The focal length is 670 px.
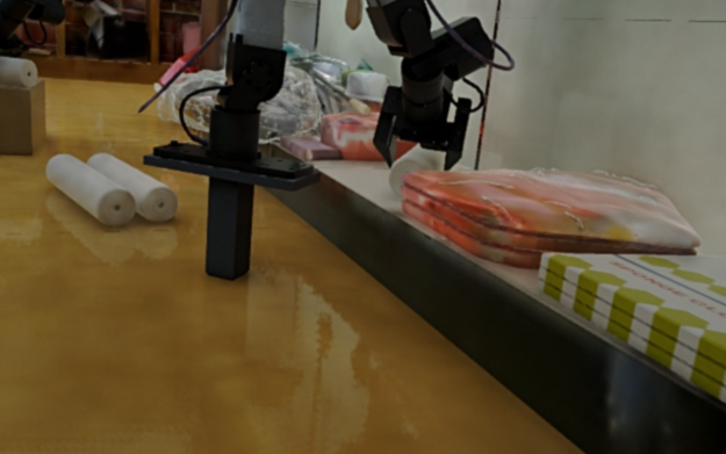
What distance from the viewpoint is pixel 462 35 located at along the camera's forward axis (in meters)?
0.89

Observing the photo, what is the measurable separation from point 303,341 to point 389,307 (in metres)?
0.15

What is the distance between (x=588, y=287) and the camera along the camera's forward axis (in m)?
0.57

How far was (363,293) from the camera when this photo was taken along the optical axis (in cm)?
87.4

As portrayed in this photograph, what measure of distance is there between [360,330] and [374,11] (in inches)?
16.01

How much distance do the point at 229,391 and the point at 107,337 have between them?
0.17 metres

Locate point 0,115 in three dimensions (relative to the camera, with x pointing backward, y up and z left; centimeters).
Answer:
(-145.1, 23.8, 77.4)

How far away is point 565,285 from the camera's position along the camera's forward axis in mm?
595

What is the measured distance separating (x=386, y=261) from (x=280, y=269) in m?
0.15

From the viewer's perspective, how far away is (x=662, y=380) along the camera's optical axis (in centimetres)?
48.4

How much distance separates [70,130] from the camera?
1.87 m

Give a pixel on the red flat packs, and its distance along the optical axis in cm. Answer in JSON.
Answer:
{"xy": [646, 213], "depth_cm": 72.0}

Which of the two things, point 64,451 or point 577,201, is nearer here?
point 64,451

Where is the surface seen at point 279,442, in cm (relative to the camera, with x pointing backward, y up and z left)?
(-53.6, -17.2, 6.6)

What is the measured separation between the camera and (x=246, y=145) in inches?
32.58

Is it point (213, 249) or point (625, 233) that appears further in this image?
point (213, 249)

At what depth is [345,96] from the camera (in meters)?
1.37

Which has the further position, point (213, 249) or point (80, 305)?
point (213, 249)
